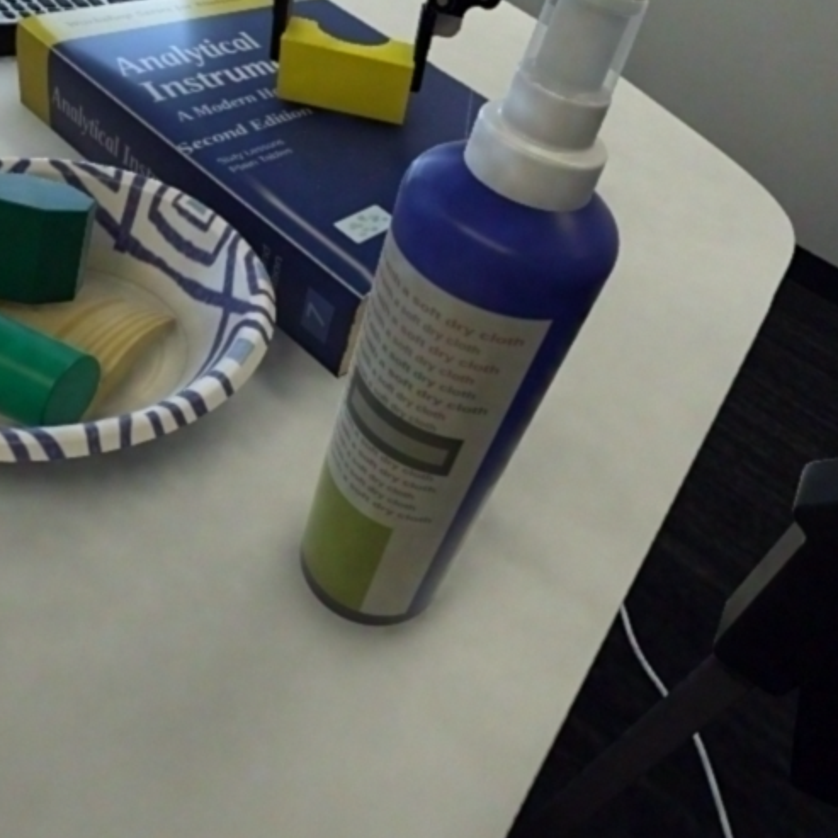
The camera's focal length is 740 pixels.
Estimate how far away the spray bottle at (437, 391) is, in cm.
17.9
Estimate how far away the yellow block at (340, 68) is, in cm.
34.2
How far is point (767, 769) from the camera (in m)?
1.065
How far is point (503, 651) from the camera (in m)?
0.238
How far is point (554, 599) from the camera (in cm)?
25.8
